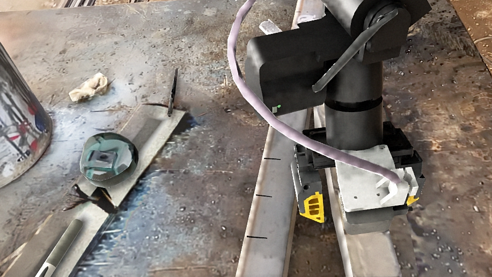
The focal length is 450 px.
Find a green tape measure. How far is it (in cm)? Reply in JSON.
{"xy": [109, 151], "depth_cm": 59.1}
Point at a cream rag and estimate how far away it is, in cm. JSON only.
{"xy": [95, 88], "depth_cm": 71.5}
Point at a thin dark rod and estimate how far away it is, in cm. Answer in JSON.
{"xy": [171, 102], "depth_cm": 68.9}
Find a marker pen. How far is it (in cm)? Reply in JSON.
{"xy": [63, 242], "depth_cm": 52.7}
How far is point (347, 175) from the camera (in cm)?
40.2
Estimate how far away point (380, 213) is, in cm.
38.5
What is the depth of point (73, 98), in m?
0.711
